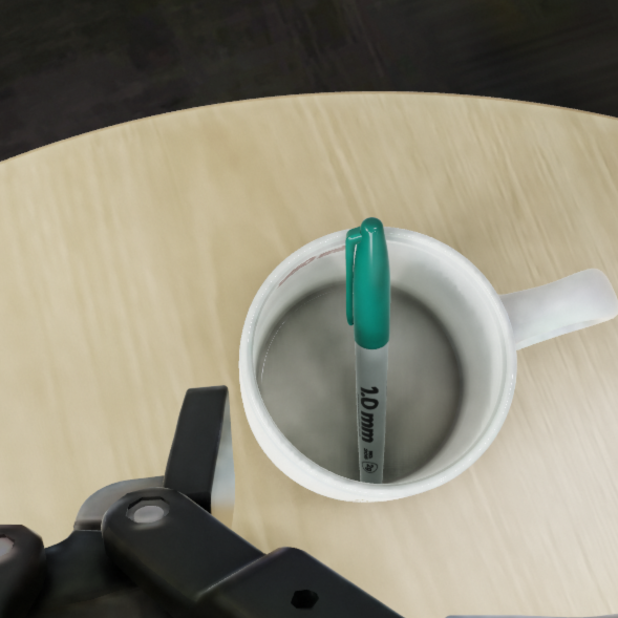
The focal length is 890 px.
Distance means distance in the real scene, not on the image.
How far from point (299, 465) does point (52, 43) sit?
3.603 ft

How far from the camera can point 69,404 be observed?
1.269 feet

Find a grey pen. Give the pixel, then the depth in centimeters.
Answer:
(365, 359), 31.8 centimeters

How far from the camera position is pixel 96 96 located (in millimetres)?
1214

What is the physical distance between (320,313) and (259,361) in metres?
0.03

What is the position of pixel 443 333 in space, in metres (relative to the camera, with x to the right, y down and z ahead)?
(0.057, 0.010, 0.388)

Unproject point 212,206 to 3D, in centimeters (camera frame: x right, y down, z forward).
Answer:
(-4.4, -4.7, 40.2)

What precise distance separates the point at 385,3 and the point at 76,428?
100.0cm

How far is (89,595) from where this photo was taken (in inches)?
4.23

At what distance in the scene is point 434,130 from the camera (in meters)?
0.41

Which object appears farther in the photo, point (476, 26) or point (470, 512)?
point (476, 26)

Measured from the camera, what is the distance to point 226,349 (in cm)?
39.1

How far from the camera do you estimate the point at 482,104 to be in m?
0.41

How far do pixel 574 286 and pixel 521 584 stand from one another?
0.458ft

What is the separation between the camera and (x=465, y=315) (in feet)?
1.13

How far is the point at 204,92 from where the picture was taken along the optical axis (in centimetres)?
121.4
